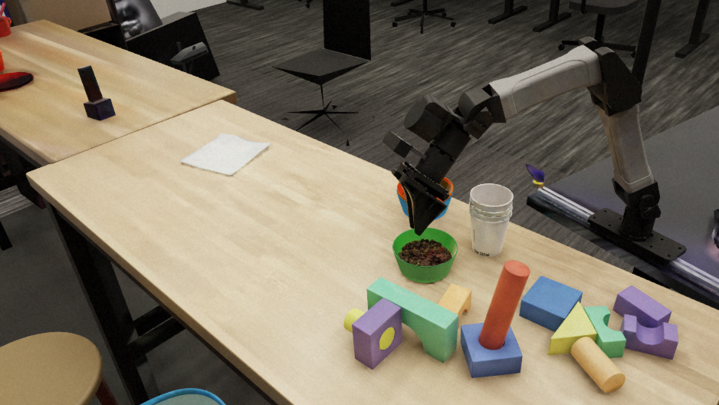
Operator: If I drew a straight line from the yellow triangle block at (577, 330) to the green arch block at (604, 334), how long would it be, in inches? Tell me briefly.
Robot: 1.5 inches
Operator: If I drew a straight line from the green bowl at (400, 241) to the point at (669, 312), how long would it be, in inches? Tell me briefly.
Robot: 18.3 inches
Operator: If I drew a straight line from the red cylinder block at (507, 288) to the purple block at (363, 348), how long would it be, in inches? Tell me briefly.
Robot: 9.3 inches
